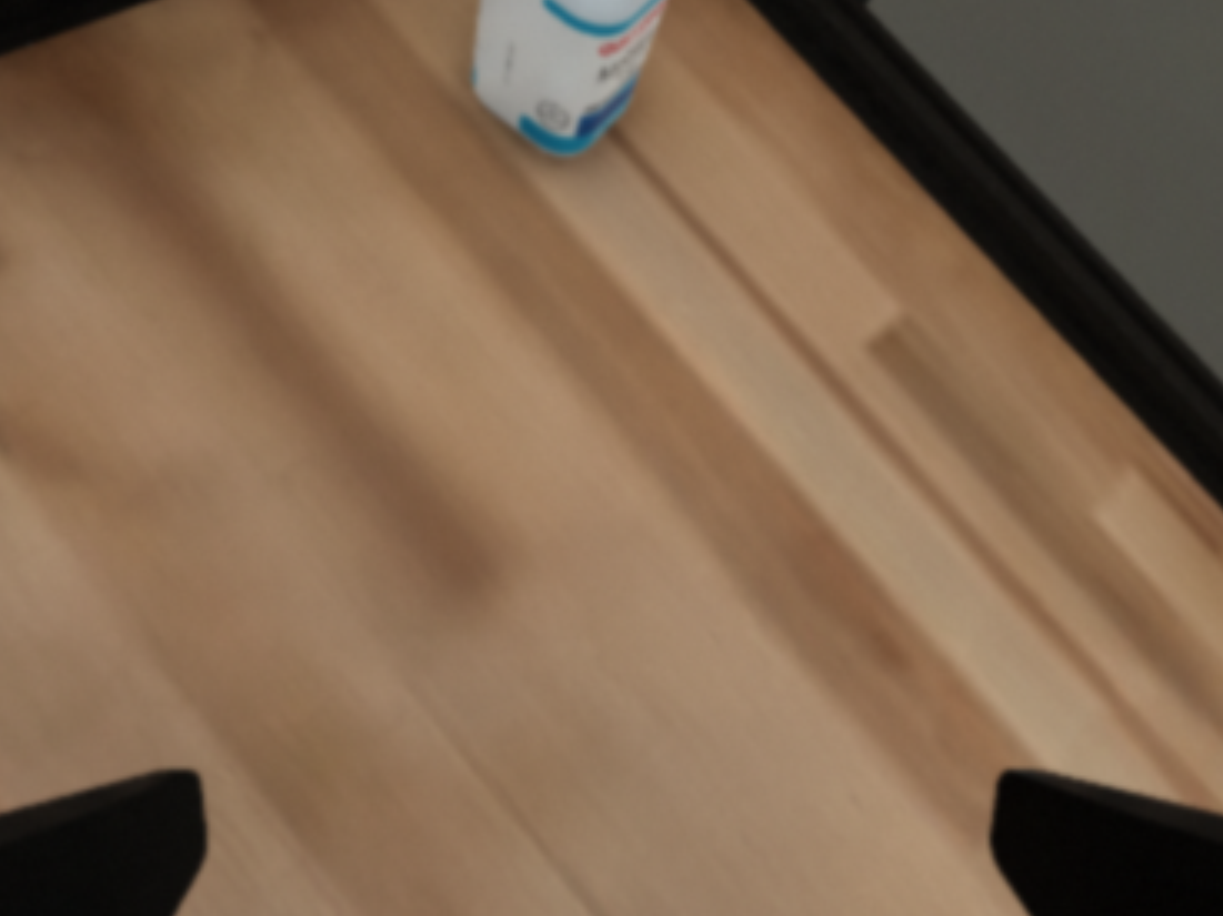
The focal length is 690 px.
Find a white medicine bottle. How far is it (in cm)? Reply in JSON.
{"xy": [554, 11], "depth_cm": 19.1}
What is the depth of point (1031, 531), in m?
0.242
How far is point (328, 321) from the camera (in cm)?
20.6
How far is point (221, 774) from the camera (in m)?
0.169
